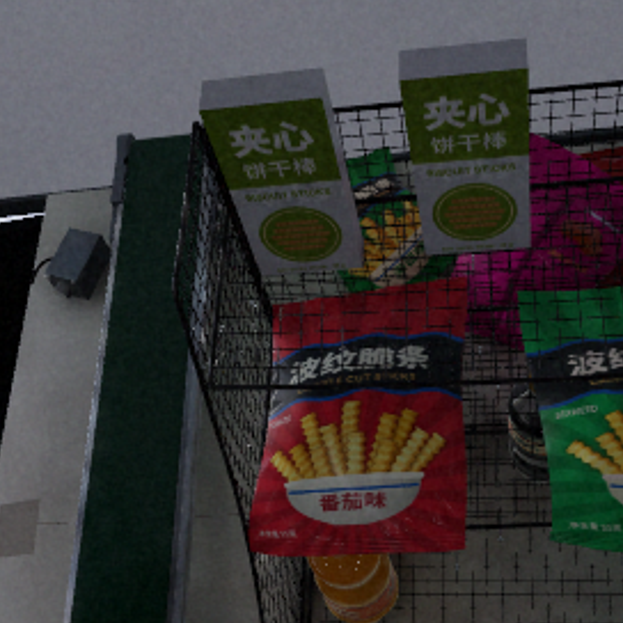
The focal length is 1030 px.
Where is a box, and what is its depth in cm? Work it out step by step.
Pixel: (259, 140)
Opposite edges: (226, 186), (343, 159)
Apparent size = √((343 - 226)² + (186 - 159)²) = 120 px
Actual size ≈ 6.6 cm
Distance from the camera = focal length × actual size / apparent size = 1030 × 6.6 / 120 = 56.6 cm
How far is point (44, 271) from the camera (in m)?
1.121
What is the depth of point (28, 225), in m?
1.570
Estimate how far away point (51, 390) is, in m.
1.047
